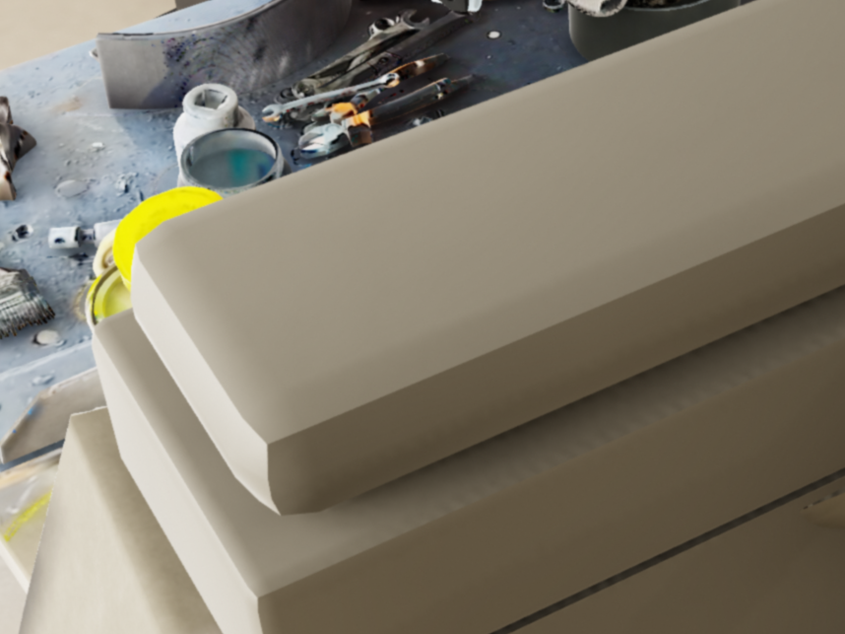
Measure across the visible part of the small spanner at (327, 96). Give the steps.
True size: about 10.6 cm
Endpoints: (273, 112), (398, 76)
Apparent size = sqrt((398 - 273)^2 + (112 - 76)^2) = 130 px
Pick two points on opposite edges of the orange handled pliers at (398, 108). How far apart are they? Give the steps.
True size: about 12.9 cm
Endpoints: (304, 134), (452, 94)
Apparent size = sqrt((452 - 304)^2 + (134 - 94)^2) = 153 px
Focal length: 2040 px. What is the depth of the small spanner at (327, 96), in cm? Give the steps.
Distance = focal length * true size / apparent size = 2040 * 10.6 / 130 = 166.3 cm
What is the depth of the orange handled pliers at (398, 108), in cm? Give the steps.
Distance = focal length * true size / apparent size = 2040 * 12.9 / 153 = 172.0 cm
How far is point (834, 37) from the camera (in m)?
0.91
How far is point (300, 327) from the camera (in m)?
0.79
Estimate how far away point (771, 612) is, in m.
0.96
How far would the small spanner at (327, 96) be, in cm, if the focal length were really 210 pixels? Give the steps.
Distance = focal length * true size / apparent size = 210 * 10.6 / 130 = 17.1 cm
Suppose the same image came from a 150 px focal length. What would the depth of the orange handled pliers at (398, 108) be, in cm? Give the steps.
Distance = focal length * true size / apparent size = 150 * 12.9 / 153 = 12.6 cm
